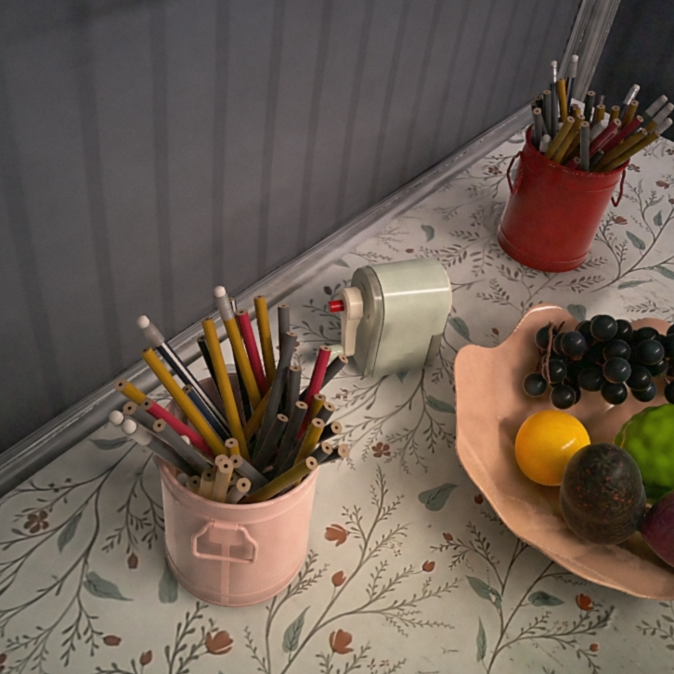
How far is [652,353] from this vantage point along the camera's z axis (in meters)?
0.55

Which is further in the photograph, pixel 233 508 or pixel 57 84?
pixel 57 84

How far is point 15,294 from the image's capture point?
0.52 metres

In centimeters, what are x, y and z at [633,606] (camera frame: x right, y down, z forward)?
(19.8, 18.0, 52.7)

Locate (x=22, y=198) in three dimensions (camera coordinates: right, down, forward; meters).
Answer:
(-0.190, -0.084, 0.481)

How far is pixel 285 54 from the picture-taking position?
60.5cm

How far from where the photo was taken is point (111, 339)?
622 millimetres

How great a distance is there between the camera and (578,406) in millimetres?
627

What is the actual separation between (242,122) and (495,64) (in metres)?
0.43

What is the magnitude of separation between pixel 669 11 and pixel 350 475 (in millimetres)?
761

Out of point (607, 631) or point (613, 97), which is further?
point (613, 97)

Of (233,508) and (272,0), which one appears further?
(272,0)

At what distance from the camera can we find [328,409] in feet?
1.35

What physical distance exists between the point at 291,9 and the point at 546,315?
30.2 cm

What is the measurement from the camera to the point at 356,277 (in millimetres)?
621

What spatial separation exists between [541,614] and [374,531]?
0.12 meters

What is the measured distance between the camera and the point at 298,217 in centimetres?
74.9
